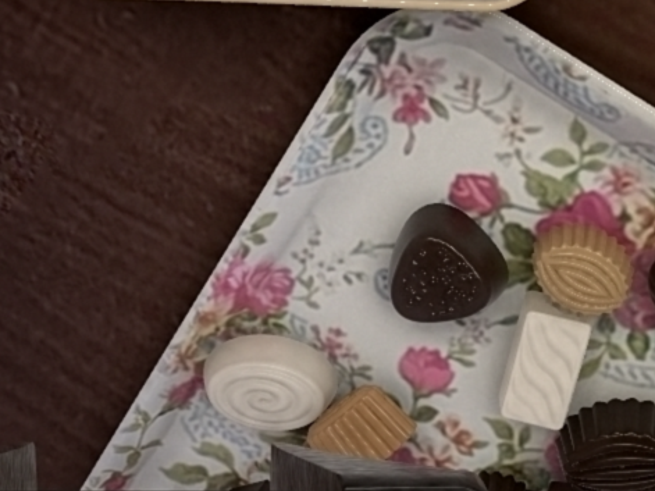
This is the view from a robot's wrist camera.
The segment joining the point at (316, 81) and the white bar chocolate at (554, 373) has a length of ten centimetres.
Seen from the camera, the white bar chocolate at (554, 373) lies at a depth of thirty-one centimetres.
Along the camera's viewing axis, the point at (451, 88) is thirty centimetres out.
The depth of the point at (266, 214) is thirty-one centimetres.
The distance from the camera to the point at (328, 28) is thirty-one centimetres.
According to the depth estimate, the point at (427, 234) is thirty centimetres from the camera.
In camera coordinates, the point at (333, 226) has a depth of thirty-two centimetres.
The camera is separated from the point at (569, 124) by thirty centimetres.
